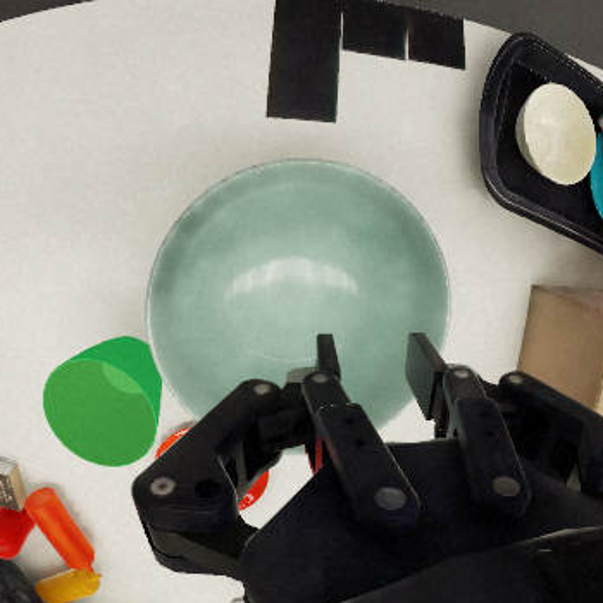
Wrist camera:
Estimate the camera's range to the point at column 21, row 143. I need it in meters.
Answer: 0.240 meters
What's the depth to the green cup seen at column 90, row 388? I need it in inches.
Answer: 10.5 inches
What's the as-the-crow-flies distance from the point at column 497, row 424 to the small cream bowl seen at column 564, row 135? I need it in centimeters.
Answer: 31.2 centimeters
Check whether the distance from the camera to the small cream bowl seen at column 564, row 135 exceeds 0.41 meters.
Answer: Nope
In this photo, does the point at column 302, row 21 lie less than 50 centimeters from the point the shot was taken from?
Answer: Yep
